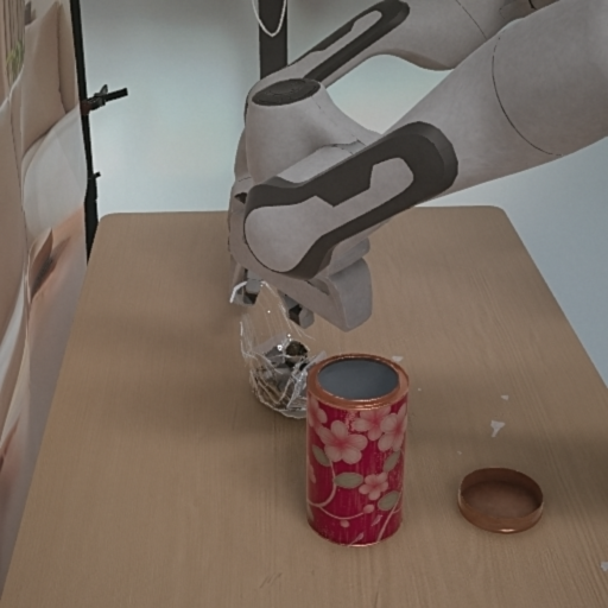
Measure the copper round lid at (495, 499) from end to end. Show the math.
Physical size ≈ 9.4 cm
Edge pixels: (458, 494), (542, 506)
Apparent size = √((542 - 458)² + (506 - 494)²) = 85 px
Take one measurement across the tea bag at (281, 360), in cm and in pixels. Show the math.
Physical size ≈ 3.8 cm
Edge pixels: (270, 357), (299, 365)
Apparent size = √((299 - 270)² + (365 - 357)²) = 30 px
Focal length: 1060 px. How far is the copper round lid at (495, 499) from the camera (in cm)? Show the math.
Depth = focal length × physical size / apparent size = 1060 × 9.4 / 85 = 117.2 cm
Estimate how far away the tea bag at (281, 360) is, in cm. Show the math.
Depth = focal length × physical size / apparent size = 1060 × 3.8 / 30 = 134.3 cm
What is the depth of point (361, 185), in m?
0.877
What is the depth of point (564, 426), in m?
1.276
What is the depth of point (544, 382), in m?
1.361
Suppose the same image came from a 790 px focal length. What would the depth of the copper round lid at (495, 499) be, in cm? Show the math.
Depth = focal length × physical size / apparent size = 790 × 9.4 / 85 = 87.4 cm
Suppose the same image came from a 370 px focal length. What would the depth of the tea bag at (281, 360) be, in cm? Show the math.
Depth = focal length × physical size / apparent size = 370 × 3.8 / 30 = 46.9 cm
